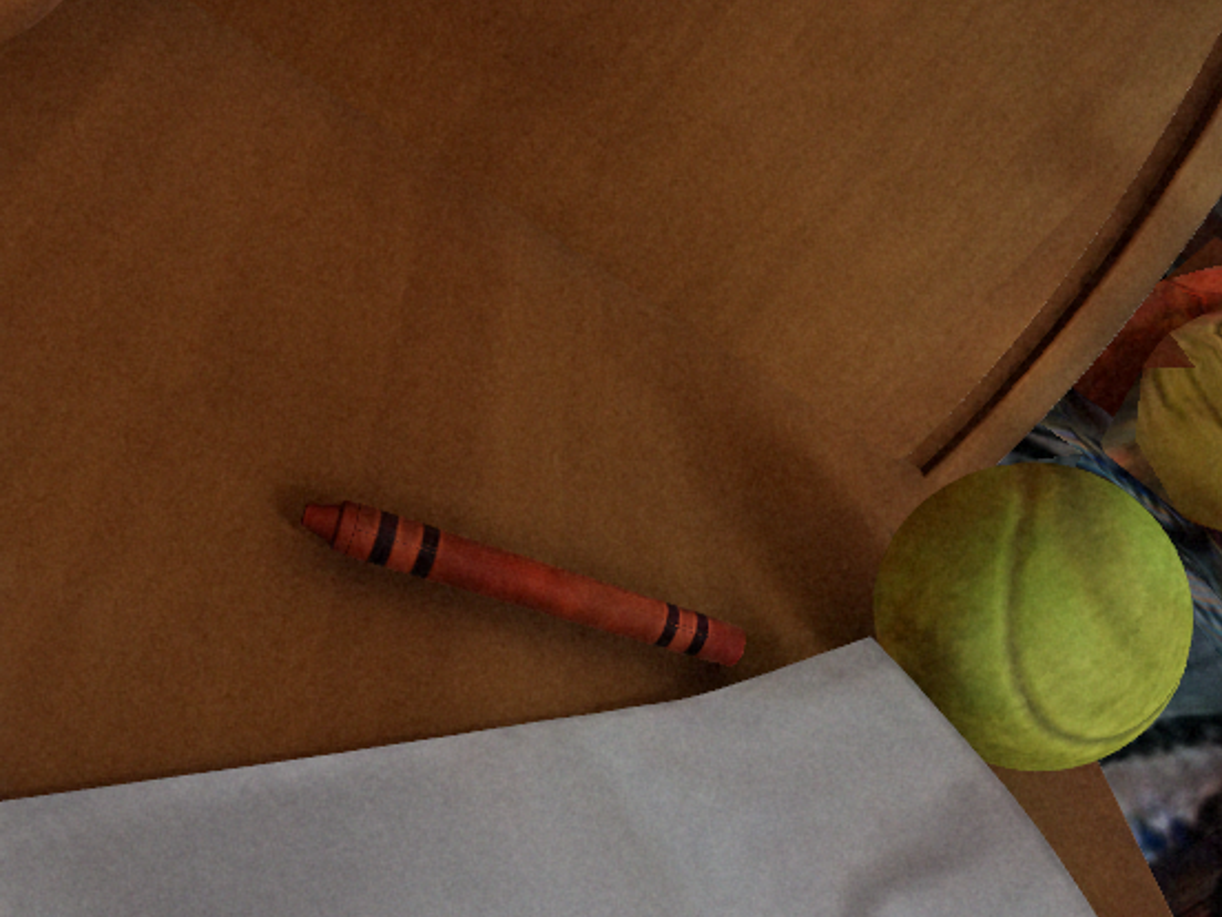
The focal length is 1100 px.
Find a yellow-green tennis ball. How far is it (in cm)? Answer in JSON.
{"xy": [1008, 610], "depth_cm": 19.7}
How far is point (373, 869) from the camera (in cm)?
11.8
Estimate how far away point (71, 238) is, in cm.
16.1
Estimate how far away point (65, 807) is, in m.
0.102
